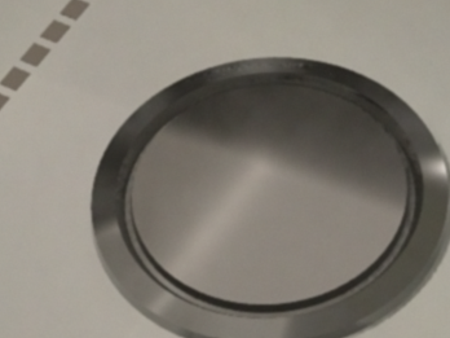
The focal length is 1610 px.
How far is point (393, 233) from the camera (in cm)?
28.5
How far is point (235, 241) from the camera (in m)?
0.285
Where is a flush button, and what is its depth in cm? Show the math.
Location: (294, 196)
Edge pixels: (130, 198), (409, 198)
Size in the image = 409 − 130 = 279 px
True size ≈ 5.1 cm
Depth = focal length × true size ÷ size in the image = 1610 × 5.1 ÷ 279 = 29.4 cm
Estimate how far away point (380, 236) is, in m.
0.285
